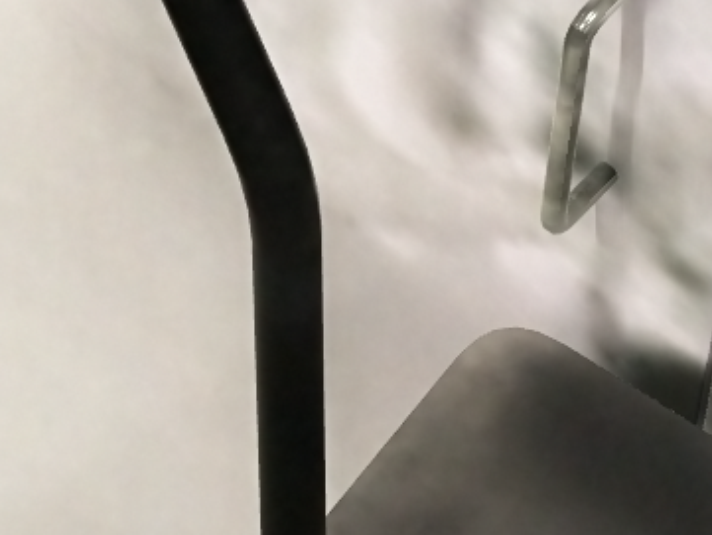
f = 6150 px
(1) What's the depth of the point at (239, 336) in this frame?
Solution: 2.10 m
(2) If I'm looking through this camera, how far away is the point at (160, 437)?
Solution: 2.20 m
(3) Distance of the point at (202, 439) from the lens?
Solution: 2.18 m
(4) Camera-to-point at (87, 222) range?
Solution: 2.12 m
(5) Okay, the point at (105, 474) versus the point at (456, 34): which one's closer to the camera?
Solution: the point at (456, 34)
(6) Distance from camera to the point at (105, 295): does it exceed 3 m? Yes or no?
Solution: no
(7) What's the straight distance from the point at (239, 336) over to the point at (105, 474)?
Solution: 0.16 m
